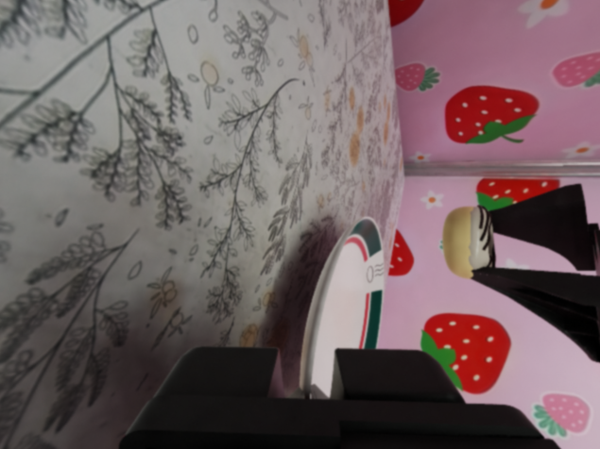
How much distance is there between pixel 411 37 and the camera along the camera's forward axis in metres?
0.425

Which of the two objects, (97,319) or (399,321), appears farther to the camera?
(399,321)

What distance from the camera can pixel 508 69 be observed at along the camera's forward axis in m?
0.430

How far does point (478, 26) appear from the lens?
0.384 meters

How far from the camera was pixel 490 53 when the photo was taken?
0.414 meters

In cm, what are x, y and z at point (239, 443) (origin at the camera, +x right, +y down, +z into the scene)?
(-0.8, 3.0, 3.2)

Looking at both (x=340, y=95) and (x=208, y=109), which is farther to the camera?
(x=340, y=95)

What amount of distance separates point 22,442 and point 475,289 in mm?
754

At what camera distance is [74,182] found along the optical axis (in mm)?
66

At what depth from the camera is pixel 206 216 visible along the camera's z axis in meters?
0.107

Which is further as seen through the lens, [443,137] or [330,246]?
[443,137]

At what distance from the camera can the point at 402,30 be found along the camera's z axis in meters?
0.419

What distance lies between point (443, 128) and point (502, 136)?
5.27 inches

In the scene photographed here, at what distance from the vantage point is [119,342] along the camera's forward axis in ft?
0.267

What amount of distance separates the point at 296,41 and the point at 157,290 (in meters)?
0.168

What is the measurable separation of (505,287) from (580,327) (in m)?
0.054

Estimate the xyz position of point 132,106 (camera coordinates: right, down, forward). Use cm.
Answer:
(-5.6, -4.0, 7.7)
